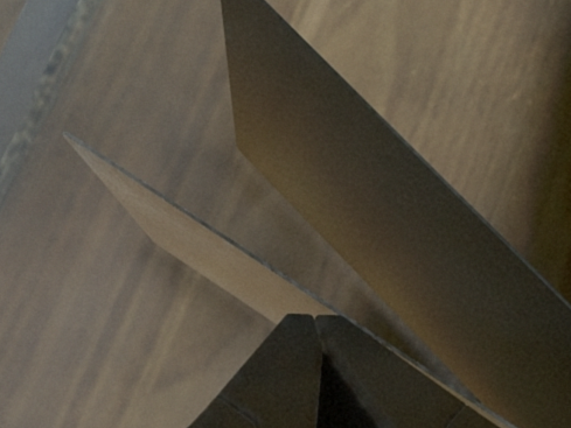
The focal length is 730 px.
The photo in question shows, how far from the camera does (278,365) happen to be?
0.085 m

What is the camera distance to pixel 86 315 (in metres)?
0.225

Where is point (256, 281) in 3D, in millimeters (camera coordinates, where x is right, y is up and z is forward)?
(-6, -13, 140)

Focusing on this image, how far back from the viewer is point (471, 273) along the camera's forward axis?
13.7 centimetres

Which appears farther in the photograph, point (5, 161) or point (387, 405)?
point (5, 161)

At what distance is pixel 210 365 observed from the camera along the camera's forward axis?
0.733ft

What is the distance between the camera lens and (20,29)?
24.4cm

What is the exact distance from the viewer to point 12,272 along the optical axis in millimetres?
227

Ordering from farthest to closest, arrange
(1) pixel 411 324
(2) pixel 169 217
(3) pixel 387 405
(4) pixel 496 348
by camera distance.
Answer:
(1) pixel 411 324 > (4) pixel 496 348 > (2) pixel 169 217 > (3) pixel 387 405

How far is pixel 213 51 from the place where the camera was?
0.245 metres

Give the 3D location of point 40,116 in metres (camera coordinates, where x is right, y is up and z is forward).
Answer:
(-0.081, 0.032, 0.238)

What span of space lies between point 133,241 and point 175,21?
77 millimetres

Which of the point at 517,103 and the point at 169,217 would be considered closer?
the point at 169,217

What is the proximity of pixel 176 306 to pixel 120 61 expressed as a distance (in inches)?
3.33

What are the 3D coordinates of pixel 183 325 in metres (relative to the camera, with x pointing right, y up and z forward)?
(-0.032, -0.035, 0.226)

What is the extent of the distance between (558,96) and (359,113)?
14.9 centimetres

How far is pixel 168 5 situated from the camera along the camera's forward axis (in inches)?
9.78

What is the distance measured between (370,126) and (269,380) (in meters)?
0.056

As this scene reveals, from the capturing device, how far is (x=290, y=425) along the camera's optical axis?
0.069 m

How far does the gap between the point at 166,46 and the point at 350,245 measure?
9.8cm

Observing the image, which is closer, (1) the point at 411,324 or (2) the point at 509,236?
(1) the point at 411,324

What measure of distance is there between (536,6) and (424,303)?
0.421ft

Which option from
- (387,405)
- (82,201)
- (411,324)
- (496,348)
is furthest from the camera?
(82,201)
